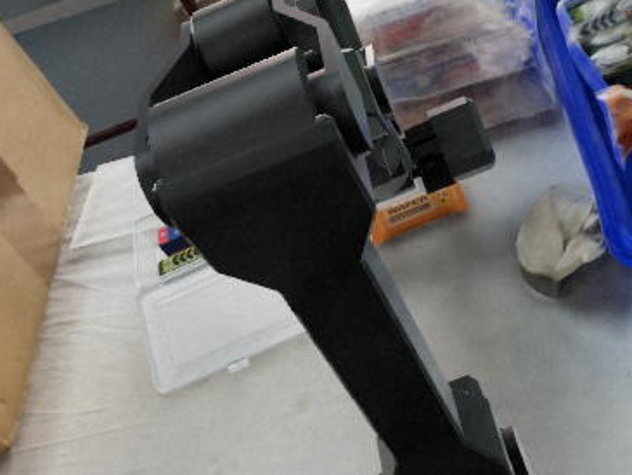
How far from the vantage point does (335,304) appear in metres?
0.385

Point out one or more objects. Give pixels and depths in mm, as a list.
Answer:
- wrapped pack (412,77): 849 mm
- crumpled cloth (554,227): 736 mm

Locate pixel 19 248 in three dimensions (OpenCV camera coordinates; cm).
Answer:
(-30.0, 1.1, 96.2)

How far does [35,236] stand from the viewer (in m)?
1.002

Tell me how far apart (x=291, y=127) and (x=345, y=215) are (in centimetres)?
4.5

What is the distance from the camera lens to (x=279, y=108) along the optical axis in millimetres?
317

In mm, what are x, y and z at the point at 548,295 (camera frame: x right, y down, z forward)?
(189, 47, 722)

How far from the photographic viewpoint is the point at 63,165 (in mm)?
1101

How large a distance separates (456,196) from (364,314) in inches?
18.25

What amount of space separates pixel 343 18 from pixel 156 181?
35.8cm

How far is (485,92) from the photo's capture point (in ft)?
2.814

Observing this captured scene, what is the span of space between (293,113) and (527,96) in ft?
1.902

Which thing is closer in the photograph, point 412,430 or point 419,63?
point 412,430

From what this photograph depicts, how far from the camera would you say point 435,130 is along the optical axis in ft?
2.398

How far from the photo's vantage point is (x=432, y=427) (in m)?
0.452

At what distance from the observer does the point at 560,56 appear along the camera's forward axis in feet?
2.644
